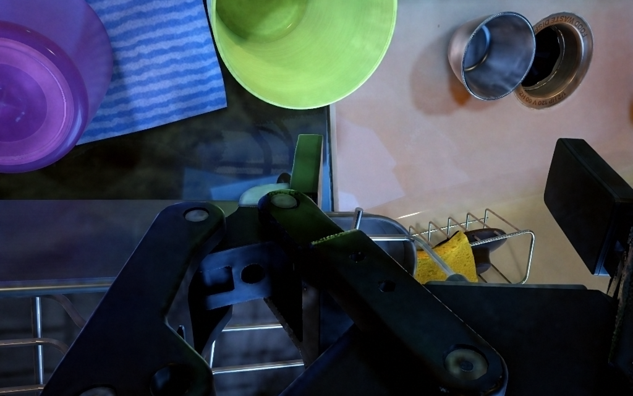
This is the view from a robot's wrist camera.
**Tell me if the metal container is wider than 20 cm.**
No

**Based on this photo, what's the distance between the wire sink caddy at pixel (519, 231) and the metal container at pixel (508, 36)?**
Around 21.3 cm

